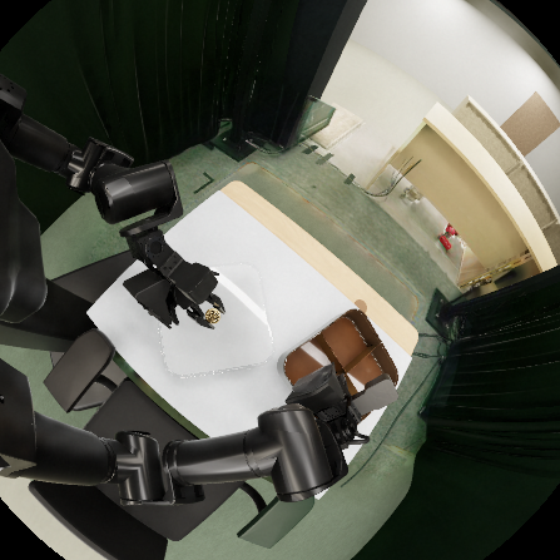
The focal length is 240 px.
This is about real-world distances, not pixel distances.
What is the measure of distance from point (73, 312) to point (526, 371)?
6.164 ft

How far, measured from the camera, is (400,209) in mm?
1727

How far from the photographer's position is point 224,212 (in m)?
0.662

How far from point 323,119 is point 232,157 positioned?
0.723 meters

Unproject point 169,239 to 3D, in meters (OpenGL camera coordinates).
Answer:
(-0.293, 0.106, -0.597)

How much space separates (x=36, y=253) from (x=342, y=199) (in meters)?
1.646

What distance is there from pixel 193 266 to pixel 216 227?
1.088ft

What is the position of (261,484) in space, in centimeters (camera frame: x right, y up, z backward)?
(-8.7, -102.7, -92.1)

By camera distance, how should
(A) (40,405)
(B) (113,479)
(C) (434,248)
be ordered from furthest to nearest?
1. (C) (434,248)
2. (A) (40,405)
3. (B) (113,479)

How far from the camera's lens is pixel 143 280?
36.0 cm

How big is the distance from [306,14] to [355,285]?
1371 mm

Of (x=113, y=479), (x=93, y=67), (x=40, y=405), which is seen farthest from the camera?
(x=40, y=405)

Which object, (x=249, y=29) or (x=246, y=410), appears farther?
(x=249, y=29)

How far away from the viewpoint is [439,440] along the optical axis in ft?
3.568

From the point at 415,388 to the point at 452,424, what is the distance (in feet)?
1.170

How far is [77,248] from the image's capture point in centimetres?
103.0

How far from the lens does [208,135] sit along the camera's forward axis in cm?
141.5

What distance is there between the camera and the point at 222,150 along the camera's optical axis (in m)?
1.453

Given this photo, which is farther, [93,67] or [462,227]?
[462,227]

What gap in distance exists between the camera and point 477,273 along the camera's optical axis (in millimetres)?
1463

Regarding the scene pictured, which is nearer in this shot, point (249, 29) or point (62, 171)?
point (62, 171)

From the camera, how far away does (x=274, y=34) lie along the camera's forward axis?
84.0cm

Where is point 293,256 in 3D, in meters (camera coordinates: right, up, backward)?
(0.038, 0.066, -0.673)
